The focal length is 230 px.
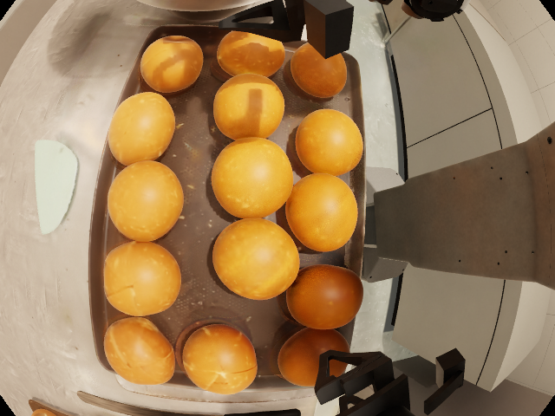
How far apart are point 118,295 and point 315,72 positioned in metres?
0.382

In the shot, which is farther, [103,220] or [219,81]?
[219,81]

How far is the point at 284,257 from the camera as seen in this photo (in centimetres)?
24.5

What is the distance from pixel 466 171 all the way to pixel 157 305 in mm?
463

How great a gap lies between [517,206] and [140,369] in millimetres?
516

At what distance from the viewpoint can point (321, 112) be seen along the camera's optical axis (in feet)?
0.933

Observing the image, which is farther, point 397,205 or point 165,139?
point 397,205

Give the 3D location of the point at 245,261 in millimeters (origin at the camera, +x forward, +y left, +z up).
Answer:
(232, 33, -55)

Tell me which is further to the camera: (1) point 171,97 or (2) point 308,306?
(1) point 171,97

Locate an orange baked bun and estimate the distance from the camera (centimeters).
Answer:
(243,256), 23.4 centimeters

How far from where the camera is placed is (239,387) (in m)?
0.220

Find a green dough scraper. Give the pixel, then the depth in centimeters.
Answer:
(49, 185), 23.8 centimeters

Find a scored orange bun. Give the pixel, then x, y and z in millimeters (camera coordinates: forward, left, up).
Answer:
(133,289), at (201, 153, -87)

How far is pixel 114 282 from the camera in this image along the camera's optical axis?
0.198 meters

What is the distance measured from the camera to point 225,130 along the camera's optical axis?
0.273m

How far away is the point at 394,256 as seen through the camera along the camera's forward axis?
1.508 feet

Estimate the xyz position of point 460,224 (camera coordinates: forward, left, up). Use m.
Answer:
(0.287, -0.294, -0.027)

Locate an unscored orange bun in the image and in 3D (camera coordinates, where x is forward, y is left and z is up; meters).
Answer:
(334, 301), at (0.247, -0.066, -0.108)

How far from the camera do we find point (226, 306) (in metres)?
0.284

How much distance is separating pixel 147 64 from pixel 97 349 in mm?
411

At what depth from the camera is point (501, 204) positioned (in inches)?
8.31
